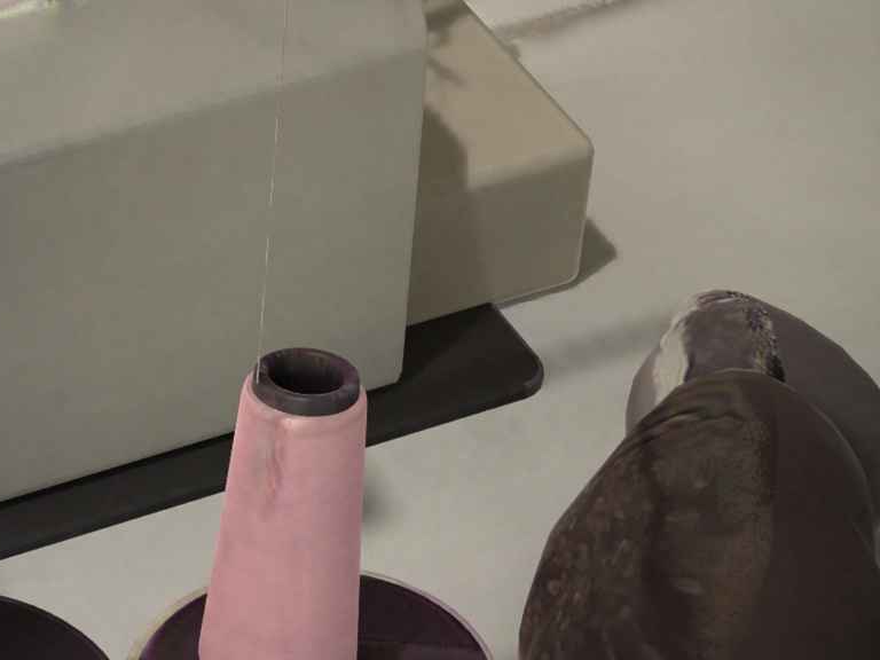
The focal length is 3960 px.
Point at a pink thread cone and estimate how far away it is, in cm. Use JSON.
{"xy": [305, 568], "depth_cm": 118.8}
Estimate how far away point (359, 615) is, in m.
1.263
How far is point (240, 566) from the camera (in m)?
1.194
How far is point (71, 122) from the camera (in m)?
1.363
